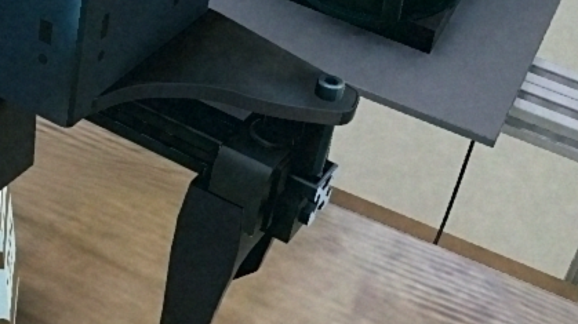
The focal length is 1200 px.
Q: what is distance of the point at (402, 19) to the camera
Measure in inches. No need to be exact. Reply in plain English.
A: Estimated at 22 inches.
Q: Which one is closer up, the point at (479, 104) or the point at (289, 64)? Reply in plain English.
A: The point at (289, 64), it seems.
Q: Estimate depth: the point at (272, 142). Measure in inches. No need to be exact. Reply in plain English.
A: It's roughly 9 inches from the lens.
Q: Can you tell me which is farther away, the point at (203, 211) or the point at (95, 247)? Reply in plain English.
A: The point at (95, 247), by depth.
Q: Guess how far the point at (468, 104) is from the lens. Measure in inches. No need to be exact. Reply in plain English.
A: Approximately 22 inches.
